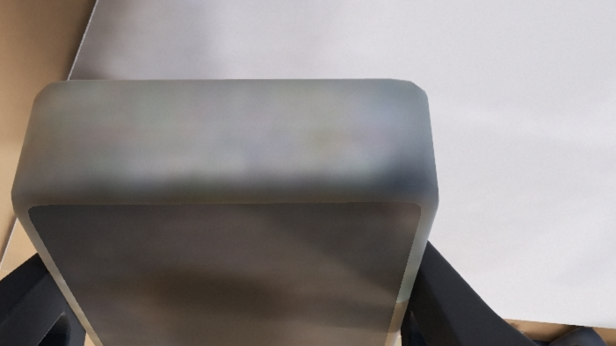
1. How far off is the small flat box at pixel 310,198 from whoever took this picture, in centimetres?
9.9 centimetres
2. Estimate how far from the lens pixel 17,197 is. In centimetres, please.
9.9 centimetres
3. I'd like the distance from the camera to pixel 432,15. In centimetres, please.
14.4 centimetres
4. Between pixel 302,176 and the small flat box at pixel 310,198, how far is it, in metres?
0.003 metres
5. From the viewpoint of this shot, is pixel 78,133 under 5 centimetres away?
no
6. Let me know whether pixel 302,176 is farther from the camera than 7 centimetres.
yes
